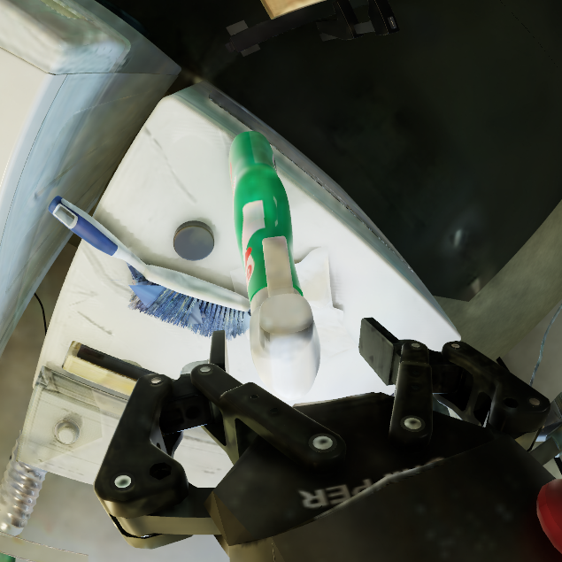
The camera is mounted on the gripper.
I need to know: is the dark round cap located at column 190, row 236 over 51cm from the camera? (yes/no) No.
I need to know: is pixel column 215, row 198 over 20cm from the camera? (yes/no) Yes.
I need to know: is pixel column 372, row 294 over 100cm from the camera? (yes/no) No.
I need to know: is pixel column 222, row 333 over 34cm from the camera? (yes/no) No.
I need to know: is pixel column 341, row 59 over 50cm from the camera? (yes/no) Yes.
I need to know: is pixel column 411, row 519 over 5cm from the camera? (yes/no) No.
